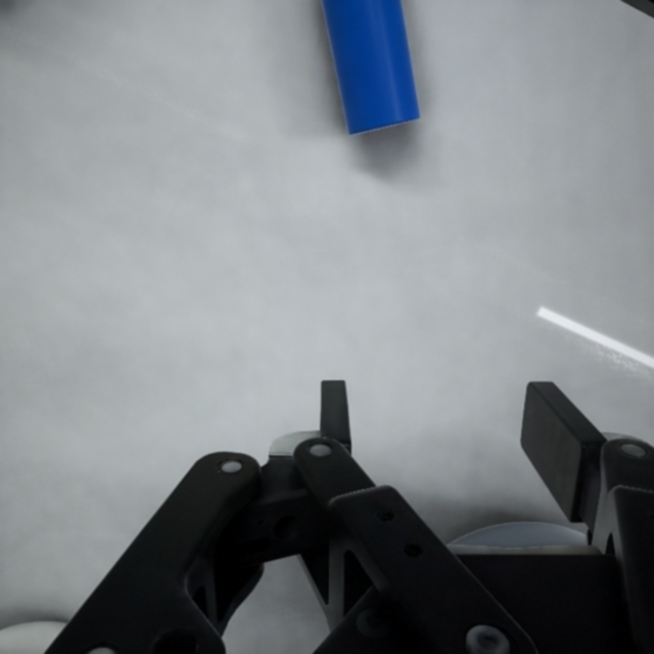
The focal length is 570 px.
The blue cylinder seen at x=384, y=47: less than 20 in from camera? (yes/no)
Yes.

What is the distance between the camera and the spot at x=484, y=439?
Approximately 11.4 in.

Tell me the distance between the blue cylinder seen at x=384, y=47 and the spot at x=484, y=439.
Approximately 7.4 in.

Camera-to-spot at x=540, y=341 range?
Approximately 10.8 in.

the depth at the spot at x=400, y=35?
Approximately 8.4 in.

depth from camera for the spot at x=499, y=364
Approximately 11.0 in.

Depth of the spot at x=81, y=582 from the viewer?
Approximately 12.4 in.

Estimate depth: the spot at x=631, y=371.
Approximately 11.0 in.

